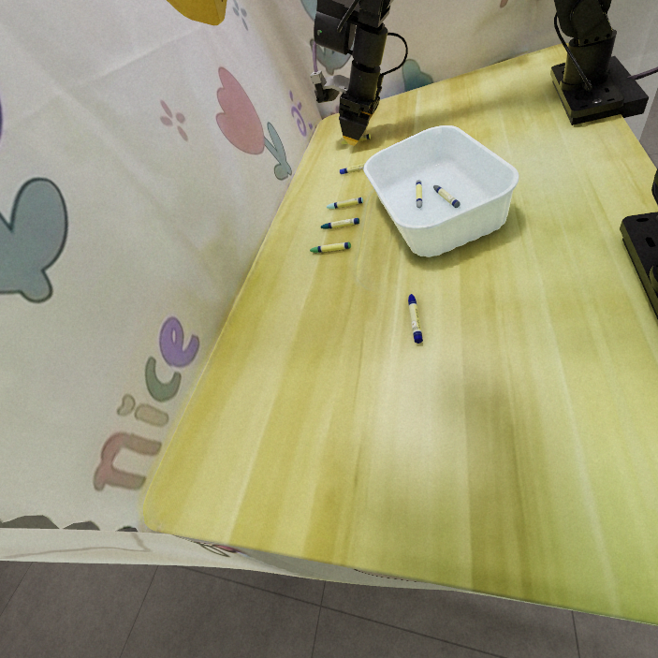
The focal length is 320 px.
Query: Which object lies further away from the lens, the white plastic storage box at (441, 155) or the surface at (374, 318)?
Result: The white plastic storage box at (441, 155)
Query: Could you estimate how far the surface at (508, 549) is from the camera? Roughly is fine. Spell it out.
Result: Twenty-three centimetres
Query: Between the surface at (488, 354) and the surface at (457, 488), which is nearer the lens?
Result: The surface at (457, 488)
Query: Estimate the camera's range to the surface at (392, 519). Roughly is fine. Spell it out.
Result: Twenty-seven centimetres
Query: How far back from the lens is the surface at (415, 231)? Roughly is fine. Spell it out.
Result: Thirty-nine centimetres
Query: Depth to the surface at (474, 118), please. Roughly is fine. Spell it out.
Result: Sixty centimetres
